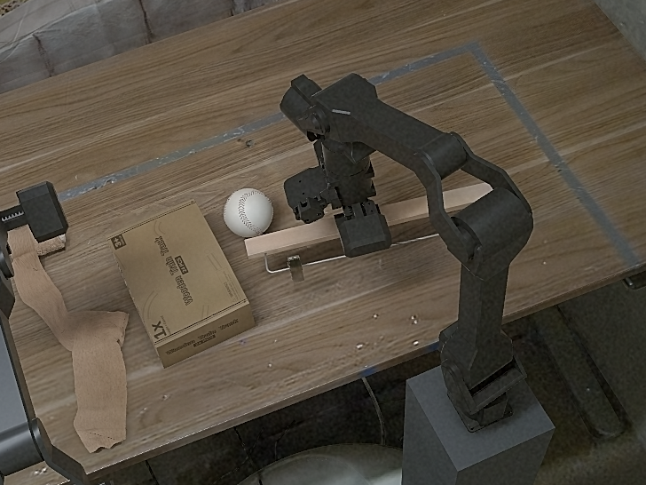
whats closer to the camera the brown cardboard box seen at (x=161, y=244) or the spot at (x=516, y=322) The brown cardboard box seen at (x=161, y=244).
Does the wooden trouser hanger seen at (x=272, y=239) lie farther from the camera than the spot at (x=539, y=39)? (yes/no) No.
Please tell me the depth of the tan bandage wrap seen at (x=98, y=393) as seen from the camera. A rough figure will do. Approximately 1.3 m.
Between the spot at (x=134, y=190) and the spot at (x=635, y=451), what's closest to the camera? The spot at (x=134, y=190).
